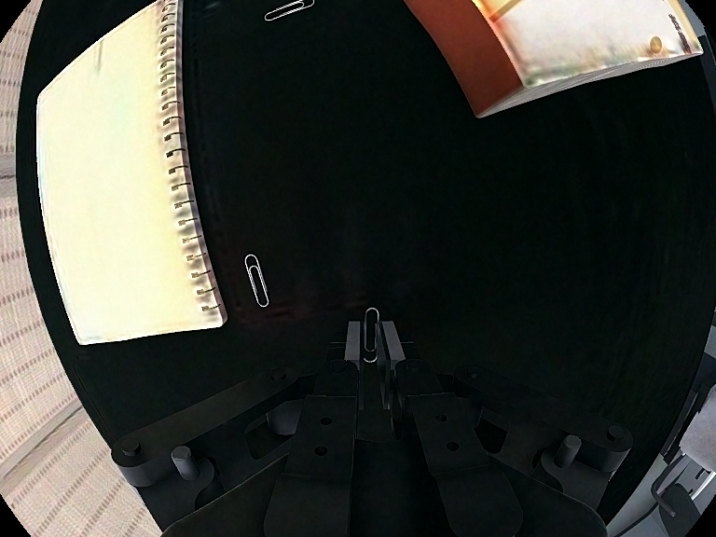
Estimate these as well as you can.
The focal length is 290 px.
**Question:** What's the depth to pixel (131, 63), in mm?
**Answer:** I'd estimate 105 mm.

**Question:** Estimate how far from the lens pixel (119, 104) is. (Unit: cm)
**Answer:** Close to 11.1 cm.

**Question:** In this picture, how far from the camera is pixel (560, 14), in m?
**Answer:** 0.066 m from the camera.

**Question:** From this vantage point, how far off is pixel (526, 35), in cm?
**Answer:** 7.1 cm.

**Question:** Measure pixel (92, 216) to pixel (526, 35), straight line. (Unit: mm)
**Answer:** ~239 mm

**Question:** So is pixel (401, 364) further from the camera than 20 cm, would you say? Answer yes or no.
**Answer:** no

